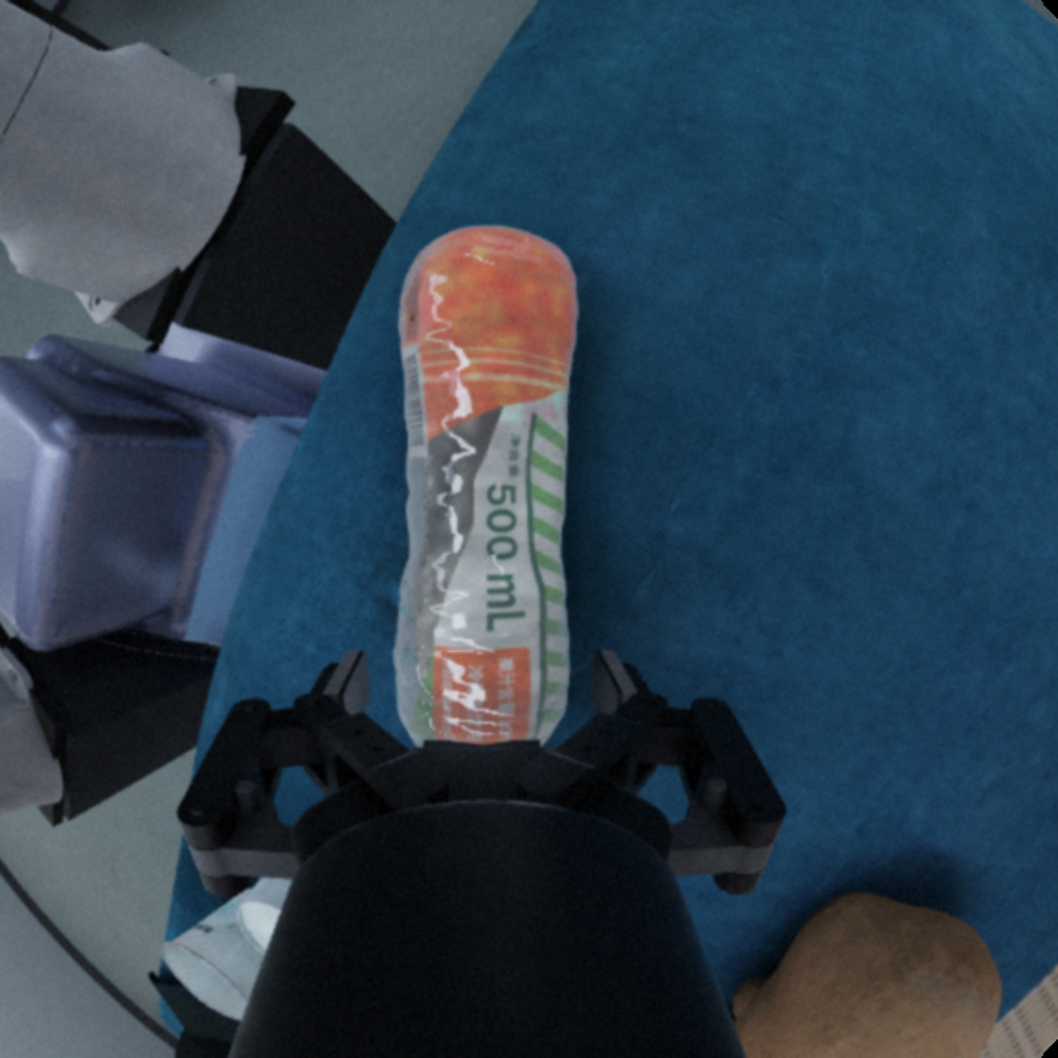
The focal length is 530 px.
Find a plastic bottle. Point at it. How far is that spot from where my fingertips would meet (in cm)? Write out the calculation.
Where the fingertips would meet: pixel (479, 668), depth ~ 20.0 cm
Plastic bottle: pixel (502, 651), depth ~ 16.6 cm
Forward = object depth - fingertip depth = 16.6 - 20.0 = -3.4 cm
Right of the fingertips ~ 0.7 cm
Down from the fingertips ~ -1.5 cm
Total distance = sqrt(forward**2 + right**2 + down**2) = sqrt((-3.4)**2 + 0.7**2 + (-1.5)**2) = 3.8 cm
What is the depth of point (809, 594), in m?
0.192
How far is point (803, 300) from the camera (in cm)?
18.1
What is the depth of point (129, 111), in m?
0.164
